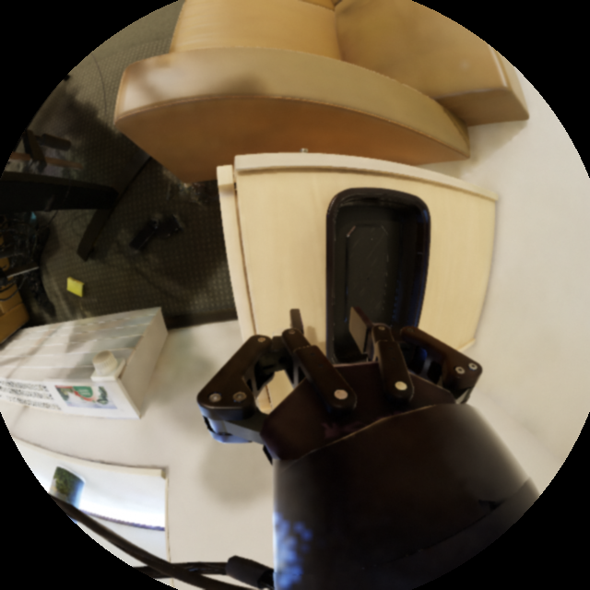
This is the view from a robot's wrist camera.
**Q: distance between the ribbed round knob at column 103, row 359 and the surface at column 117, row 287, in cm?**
About 64.4 centimeters.

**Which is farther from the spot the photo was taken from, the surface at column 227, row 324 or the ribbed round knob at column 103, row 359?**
Looks like the surface at column 227, row 324.

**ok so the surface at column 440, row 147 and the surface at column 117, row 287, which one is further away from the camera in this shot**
The surface at column 117, row 287 sits farther back.

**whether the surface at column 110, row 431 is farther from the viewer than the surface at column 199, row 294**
no

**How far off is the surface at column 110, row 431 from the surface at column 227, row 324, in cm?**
Roughly 61.4 centimeters.

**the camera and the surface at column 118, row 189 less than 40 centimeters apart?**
no

